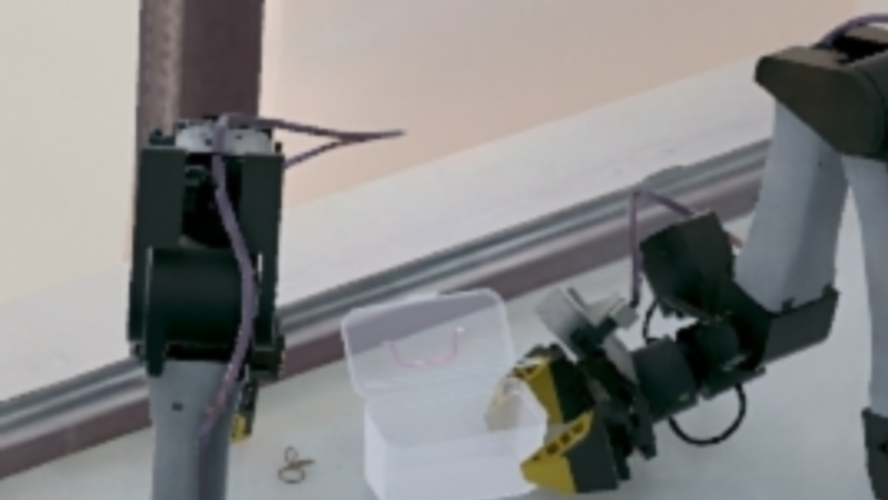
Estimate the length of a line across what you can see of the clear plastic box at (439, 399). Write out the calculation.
Physical size ≈ 12.2 cm
Endpoints: (364, 412), (526, 385)
Apparent size = √((526 - 364)² + (412 - 385)²) = 164 px
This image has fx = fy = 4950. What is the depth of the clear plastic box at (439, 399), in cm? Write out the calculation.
Distance from the camera = focal length × physical size / apparent size = 4950 × 12.2 / 164 = 368.2 cm
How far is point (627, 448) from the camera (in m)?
3.60
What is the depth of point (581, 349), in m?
3.57
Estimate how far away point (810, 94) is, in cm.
344.2
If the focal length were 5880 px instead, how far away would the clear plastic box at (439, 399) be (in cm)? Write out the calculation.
Distance from the camera = focal length × physical size / apparent size = 5880 × 12.2 / 164 = 437.4 cm
